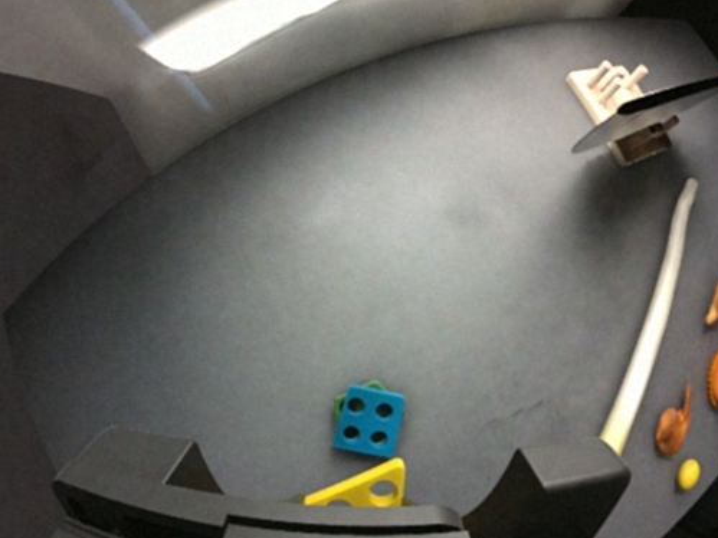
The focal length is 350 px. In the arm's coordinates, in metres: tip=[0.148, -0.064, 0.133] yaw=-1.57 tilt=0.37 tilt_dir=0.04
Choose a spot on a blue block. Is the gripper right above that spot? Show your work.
Blue block: pixel (366, 445)
Going straight down, the gripper lands at: (352, 446)
Offset right in the image ≈ 0.009 m
Offset up in the image ≈ 0.001 m
Image right, in the arm's axes = (cos(yaw), sin(yaw)) = (cos(-1.57), sin(-1.57)) = (0.001, -1.000)
Image up, in the arm's axes = (-sin(yaw), cos(yaw)) = (1.000, 0.001)
Move = offset right · image right + offset up · image up = 0.009 · (0.001, -1.000) + 0.001 · (1.000, 0.001) = (0.001, -0.009) m
Goal = tip + move = (0.148, -0.064) + (0.001, -0.009) = (0.149, -0.073) m
Length of the move = √(0.001² + (-0.009)²) = 0.009 m
Lined up (within 0.02 m)? 0.009 < 0.02, so yes
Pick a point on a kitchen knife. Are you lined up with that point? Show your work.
Kitchen knife: pixel (658, 105)
Going straight down, the gripper lands at: (352, 446)
Offset right in the image ≈ 0.158 m
Offset up in the image ≈ 0.198 m
Image right, in the arm's axes = (cos(yaw), sin(yaw)) = (cos(-1.57), sin(-1.57)) = (0.001, -1.000)
Image up, in the arm's axes = (-sin(yaw), cos(yaw)) = (1.000, 0.001)
Move = offset right · image right + offset up · image up = 0.158 · (0.001, -1.000) + 0.198 · (1.000, 0.001) = (0.198, -0.158) m
Goal = tip + move = (0.148, -0.064) + (0.198, -0.158) = (0.346, -0.222) m
Length of the move = √(0.198² + (-0.158)²) = 0.253 m
Lined up (within 0.02 m)? 0.253 ≥ 0.02, so no
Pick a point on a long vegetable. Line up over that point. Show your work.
Long vegetable: pixel (645, 356)
Going straight down, the gripper lands at: (352, 446)
Offset right in the image ≈ 0.247 m
Offset up in the image ≈ 0.061 m
Image right, in the arm's axes = (cos(yaw), sin(yaw)) = (cos(-1.57), sin(-1.57)) = (0.001, -1.000)
Image up, in the arm's axes = (-sin(yaw), cos(yaw)) = (1.000, 0.001)
Move = offset right · image right + offset up · image up = 0.247 · (0.001, -1.000) + 0.061 · (1.000, 0.001) = (0.061, -0.247) m
Goal = tip + move = (0.148, -0.064) + (0.061, -0.247) = (0.209, -0.311) m
Length of the move = √(0.061² + (-0.247)²) = 0.254 m
Lined up already (within 0.02 m)? 0.254 ≥ 0.02, so no
